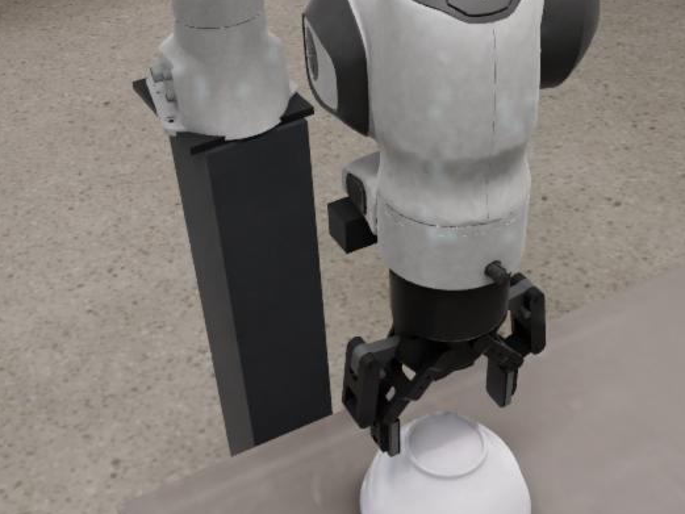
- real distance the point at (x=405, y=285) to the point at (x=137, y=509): 32 cm.
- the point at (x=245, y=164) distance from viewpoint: 118 cm.
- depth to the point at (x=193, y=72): 112 cm.
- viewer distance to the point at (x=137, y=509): 74 cm.
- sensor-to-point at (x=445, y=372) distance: 63 cm.
